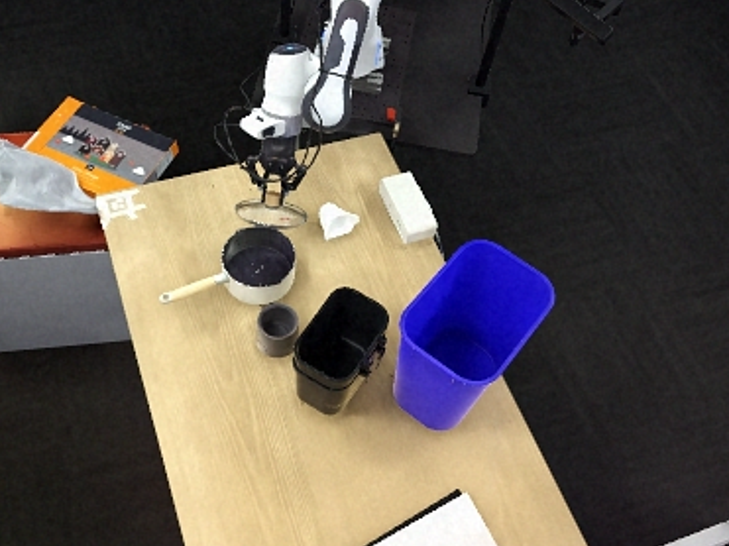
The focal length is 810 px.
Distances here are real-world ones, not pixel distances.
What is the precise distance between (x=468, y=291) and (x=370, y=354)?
11.15 inches

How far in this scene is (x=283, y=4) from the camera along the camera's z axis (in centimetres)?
217.6

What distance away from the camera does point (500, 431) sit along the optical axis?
168.8 cm

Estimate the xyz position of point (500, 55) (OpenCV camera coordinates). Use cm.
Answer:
(56.1, -90.0, 340.2)

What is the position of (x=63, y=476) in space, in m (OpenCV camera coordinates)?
(-0.859, 0.581, 2.265)

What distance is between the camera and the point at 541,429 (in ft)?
8.250

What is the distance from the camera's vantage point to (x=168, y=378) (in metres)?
1.666

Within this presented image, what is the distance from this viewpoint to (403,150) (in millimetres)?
3067

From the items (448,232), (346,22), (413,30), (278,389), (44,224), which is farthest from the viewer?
(448,232)

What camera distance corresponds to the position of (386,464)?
1.620 m

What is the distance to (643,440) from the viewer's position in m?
2.533

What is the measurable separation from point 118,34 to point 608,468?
244.6cm

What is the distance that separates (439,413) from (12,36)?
253.2cm

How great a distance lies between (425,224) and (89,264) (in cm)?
90.8

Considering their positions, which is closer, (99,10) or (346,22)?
(346,22)

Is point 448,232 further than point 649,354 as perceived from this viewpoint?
Yes

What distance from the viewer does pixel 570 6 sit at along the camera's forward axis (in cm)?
169.4
